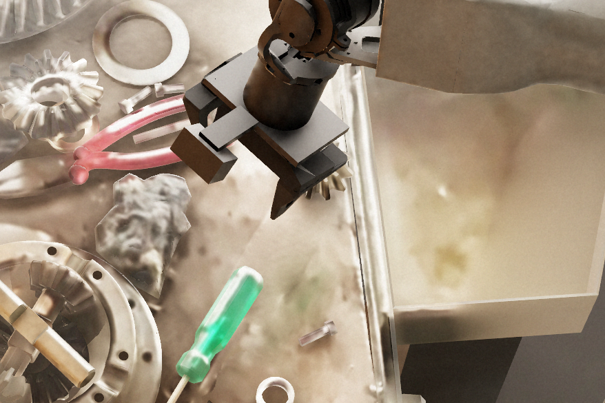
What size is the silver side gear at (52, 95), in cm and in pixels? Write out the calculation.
Real size ≈ 8.1 cm
Opposite edges: (2, 90), (98, 100)
Size in pixels = √((98 − 2)² + (100 − 90)²) = 97 px
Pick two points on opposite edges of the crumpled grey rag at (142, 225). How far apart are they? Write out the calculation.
Real size ≈ 6.3 cm
Opposite edges: (109, 211), (178, 241)
Size in pixels = √((178 − 109)² + (241 − 211)²) = 75 px
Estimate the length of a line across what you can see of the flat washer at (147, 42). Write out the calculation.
Real size ≈ 8.5 cm
Opposite edges: (92, 42), (189, 42)
Size in pixels = 189 − 92 = 97 px
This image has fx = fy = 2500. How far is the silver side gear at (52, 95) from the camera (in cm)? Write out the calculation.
Depth = focal length × real size / size in pixels = 2500 × 8.1 / 97 = 208.8 cm
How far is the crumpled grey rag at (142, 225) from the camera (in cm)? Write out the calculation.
Depth = focal length × real size / size in pixels = 2500 × 6.3 / 75 = 210.0 cm
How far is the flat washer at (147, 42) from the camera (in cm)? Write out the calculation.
Depth = focal length × real size / size in pixels = 2500 × 8.5 / 97 = 219.1 cm
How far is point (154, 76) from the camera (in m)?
2.172
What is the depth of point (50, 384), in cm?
202.4
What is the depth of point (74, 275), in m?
1.998
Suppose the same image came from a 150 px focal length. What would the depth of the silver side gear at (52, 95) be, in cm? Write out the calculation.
Depth = focal length × real size / size in pixels = 150 × 8.1 / 97 = 12.5 cm
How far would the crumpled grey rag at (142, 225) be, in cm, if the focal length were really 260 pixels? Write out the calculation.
Depth = focal length × real size / size in pixels = 260 × 6.3 / 75 = 21.8 cm
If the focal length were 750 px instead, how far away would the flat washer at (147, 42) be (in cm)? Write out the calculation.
Depth = focal length × real size / size in pixels = 750 × 8.5 / 97 = 65.7 cm
